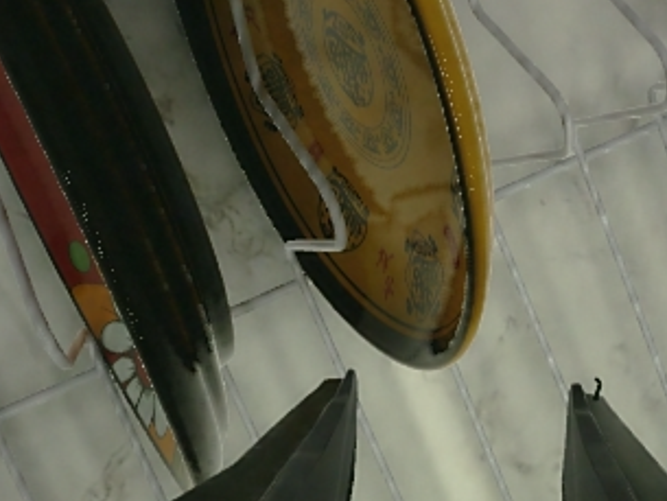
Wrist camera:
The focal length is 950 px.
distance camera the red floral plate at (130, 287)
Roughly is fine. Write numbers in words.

fifteen centimetres

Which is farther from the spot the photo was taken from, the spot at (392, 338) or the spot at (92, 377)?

the spot at (92, 377)

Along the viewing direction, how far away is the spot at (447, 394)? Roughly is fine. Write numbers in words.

thirty-one centimetres

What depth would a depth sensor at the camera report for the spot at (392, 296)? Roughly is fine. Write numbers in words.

twenty-five centimetres

